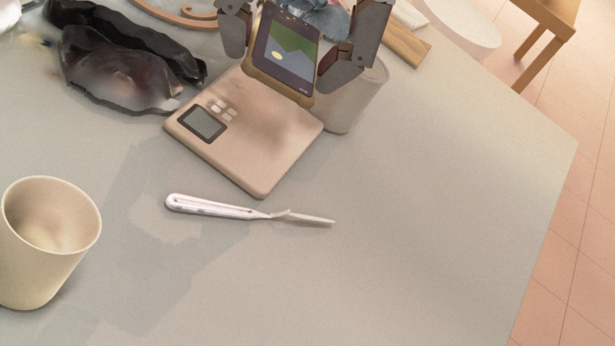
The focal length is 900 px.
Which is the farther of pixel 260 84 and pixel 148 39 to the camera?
pixel 260 84

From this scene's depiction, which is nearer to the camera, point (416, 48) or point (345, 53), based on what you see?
point (345, 53)

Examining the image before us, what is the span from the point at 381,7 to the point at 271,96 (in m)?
0.20

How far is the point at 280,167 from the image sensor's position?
0.92 m

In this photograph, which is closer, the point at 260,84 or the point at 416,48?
the point at 260,84

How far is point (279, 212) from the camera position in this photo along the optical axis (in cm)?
87.3

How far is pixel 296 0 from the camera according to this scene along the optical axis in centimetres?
118.5

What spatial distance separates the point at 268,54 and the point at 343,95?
0.491ft

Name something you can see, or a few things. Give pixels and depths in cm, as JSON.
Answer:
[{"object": "wooden sign", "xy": [157, 11], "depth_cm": 101.6}, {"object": "cream cup", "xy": [42, 206], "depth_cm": 66.9}, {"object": "black cloth", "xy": [91, 40], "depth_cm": 89.5}, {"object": "phone", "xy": [290, 62], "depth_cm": 89.6}, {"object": "kitchen scale", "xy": [258, 127], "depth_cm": 95.1}, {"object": "white utensil", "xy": [190, 206], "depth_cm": 81.6}]

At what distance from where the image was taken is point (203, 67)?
968mm

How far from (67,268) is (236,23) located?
1.124 ft

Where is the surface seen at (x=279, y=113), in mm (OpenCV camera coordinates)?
(-31, -66, 990)

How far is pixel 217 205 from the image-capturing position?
2.749 feet

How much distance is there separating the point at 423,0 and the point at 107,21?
1801 mm

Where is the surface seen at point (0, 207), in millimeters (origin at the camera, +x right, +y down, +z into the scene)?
(-211, 24, 619)

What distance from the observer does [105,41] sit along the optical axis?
907 mm

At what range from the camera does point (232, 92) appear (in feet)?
3.19

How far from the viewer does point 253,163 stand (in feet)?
2.96
